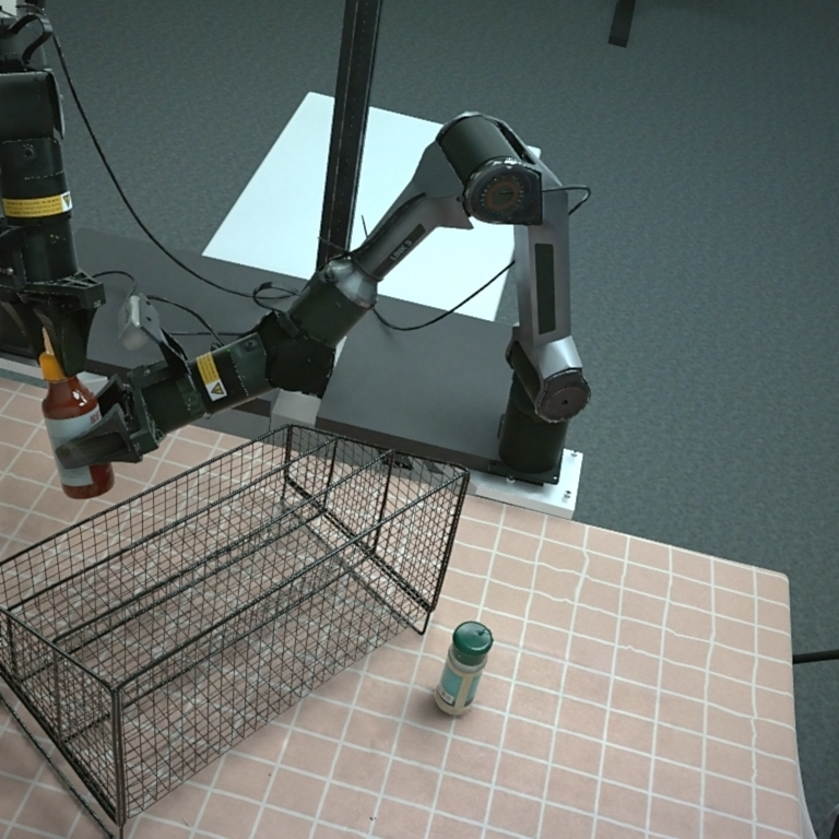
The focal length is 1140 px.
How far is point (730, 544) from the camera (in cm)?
235.1
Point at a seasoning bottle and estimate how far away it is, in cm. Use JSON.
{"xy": [461, 686], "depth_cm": 103.9}
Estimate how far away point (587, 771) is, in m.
1.049
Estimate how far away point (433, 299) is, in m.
1.520
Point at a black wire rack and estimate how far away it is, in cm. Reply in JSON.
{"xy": [97, 793], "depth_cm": 91.3}
